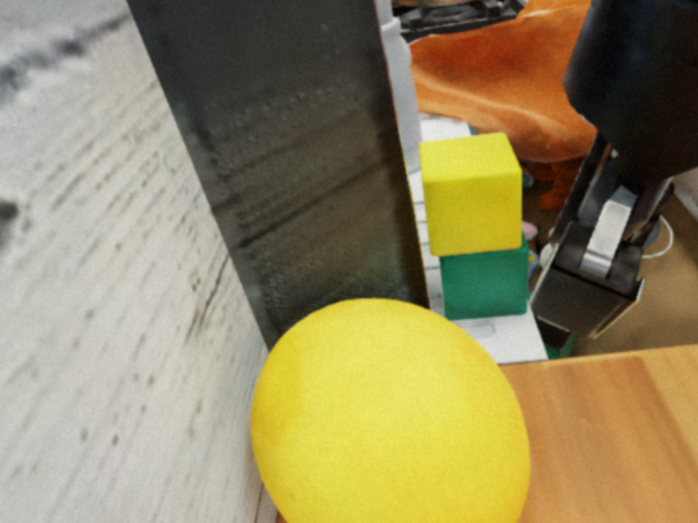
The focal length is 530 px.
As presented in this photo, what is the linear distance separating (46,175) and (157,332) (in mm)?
34

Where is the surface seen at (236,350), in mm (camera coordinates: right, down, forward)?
(-27, 22, 133)

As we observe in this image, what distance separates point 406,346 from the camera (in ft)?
0.332

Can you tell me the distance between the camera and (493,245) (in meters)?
0.169

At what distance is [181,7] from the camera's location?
10.3cm

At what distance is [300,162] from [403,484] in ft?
0.231

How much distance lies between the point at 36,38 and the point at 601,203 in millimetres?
171

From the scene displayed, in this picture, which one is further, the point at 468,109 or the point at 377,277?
the point at 468,109

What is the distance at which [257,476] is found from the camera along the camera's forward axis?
135 millimetres

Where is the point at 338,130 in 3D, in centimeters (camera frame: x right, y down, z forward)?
(-0.2, -2.8, 11.6)

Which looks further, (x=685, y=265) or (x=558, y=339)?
(x=685, y=265)

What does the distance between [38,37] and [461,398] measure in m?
0.087

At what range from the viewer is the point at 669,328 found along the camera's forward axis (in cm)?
28.4

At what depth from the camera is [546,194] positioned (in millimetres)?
351

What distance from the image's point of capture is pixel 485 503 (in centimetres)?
9.3

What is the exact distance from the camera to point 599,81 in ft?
0.564

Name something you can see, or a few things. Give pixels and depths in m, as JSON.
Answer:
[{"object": "yellow cube", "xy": [476, 184], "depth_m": 0.157}, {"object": "green cube", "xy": [468, 296], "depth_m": 0.183}]

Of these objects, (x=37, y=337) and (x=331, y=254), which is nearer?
(x=37, y=337)
